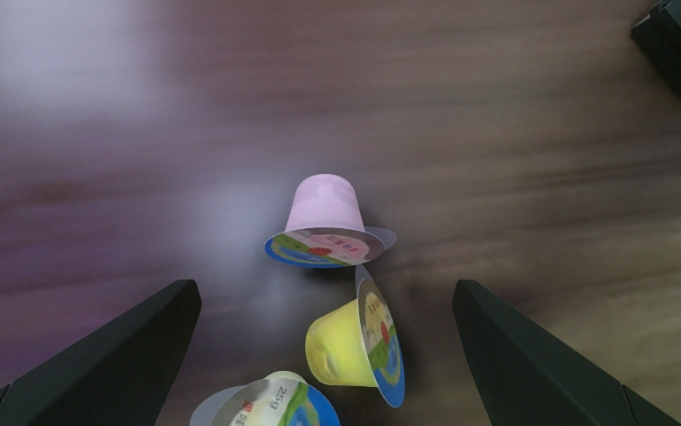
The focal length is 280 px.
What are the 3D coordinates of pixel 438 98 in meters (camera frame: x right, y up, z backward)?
(0.053, 0.062, -0.153)

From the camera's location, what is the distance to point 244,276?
5.41 inches

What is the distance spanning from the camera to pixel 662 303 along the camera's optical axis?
0.518ft

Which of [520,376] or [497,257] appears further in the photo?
[497,257]

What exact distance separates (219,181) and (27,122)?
9.1 centimetres

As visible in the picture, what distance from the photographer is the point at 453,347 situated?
0.476 ft

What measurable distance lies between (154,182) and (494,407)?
15.5cm

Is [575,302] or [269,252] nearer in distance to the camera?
[269,252]

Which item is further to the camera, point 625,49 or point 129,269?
point 625,49

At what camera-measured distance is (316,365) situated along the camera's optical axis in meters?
0.11

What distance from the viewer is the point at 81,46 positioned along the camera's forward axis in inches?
5.39

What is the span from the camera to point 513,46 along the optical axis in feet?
0.52

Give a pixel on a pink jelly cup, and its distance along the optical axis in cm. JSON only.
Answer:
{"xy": [322, 213], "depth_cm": 10.8}

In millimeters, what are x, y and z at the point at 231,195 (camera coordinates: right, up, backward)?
(-54, 9, -139)

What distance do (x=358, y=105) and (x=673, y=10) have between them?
173mm

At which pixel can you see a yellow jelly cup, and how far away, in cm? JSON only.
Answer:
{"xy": [364, 343], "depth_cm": 9.7}

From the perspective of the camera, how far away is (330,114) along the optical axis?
147 mm

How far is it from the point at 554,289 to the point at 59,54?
27.7 cm

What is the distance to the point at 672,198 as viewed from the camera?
163 millimetres
